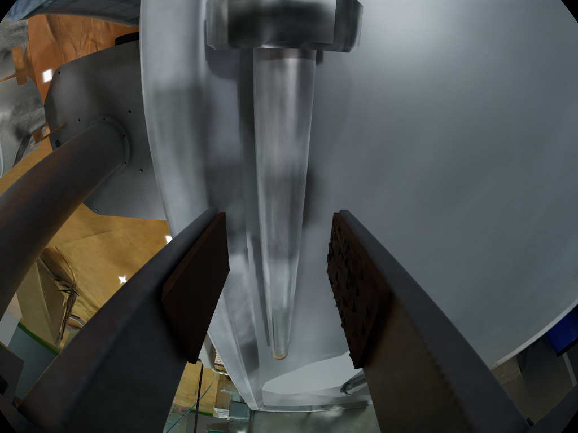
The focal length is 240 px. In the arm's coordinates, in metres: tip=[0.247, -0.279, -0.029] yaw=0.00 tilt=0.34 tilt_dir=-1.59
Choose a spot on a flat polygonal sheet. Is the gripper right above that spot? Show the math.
Flat polygonal sheet: at (291, 380)
Spot straight below the gripper: (279, 223)
Error right in the picture ≈ 0.022 m
Error up in the picture ≈ -0.411 m
Picture right, in the arm's axes = (cos(yaw), sin(yaw)) = (cos(0.00), sin(0.00)) = (1.000, 0.000)
Picture up, in the arm's axes = (-sin(yaw), cos(yaw)) = (0.000, 1.000)
Move = error right × picture right + error up × picture up = 0.022 × (1.000, 0.000) + (-0.411) × (0.000, 1.000) = (0.022, -0.411) m
New position = tip + move = (0.247, -0.279) + (0.022, -0.411) = (0.269, -0.690) m
Length of the move = √(0.022² + (-0.411)²) = 0.412 m
Lined up (within 0.02 m)? 0.412 ≥ 0.02, so no
